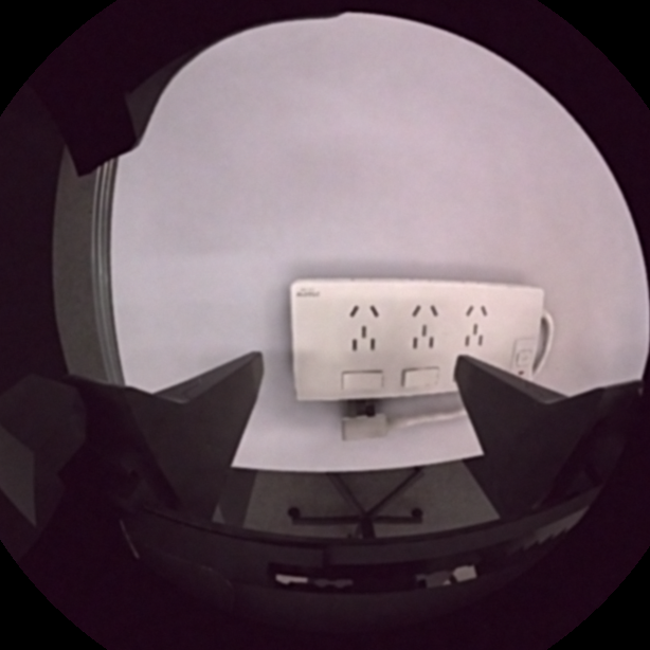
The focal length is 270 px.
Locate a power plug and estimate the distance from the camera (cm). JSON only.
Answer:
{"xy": [349, 428], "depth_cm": 18.6}

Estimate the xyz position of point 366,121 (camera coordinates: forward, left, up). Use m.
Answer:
(0.168, -0.033, 0.161)

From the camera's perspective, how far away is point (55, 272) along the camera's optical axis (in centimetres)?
75.3

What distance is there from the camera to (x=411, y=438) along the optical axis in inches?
9.00

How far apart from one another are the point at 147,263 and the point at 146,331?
60 millimetres

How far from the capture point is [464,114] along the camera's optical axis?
0.539 ft

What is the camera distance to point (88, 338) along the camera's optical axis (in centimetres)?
82.3

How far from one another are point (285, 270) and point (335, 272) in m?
0.037

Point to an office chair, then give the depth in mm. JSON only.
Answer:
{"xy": [371, 516], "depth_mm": 882}

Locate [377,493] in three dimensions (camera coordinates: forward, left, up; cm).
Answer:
(100.9, -23.1, -74.6)

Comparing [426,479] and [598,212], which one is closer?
[598,212]

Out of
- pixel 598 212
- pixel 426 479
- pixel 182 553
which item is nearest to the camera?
pixel 182 553

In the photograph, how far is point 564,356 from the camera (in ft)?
0.713

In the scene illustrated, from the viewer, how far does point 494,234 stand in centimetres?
18.9

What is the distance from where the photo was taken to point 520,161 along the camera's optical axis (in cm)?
17.3

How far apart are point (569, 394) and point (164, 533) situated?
392mm

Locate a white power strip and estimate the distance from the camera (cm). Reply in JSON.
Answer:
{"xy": [407, 344], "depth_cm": 18.1}

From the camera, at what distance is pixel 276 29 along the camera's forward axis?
0.139 metres

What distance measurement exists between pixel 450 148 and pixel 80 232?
4.108ft

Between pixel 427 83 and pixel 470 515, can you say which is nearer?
pixel 427 83
